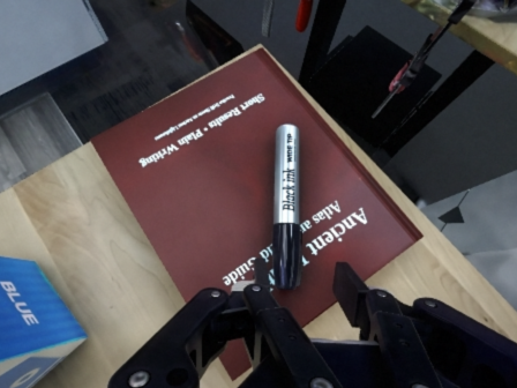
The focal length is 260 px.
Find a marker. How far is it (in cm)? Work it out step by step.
Location: (291, 186)
Endpoints: (274, 173), (298, 173)
Size in the image = 298 - 274 = 24 px
Actual size ≈ 2.0 cm
Depth = focal length × actual size / size in the image = 260 × 2.0 / 24 = 21.7 cm
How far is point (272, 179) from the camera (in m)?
0.232
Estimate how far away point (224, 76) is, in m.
0.261
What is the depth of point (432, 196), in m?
1.219
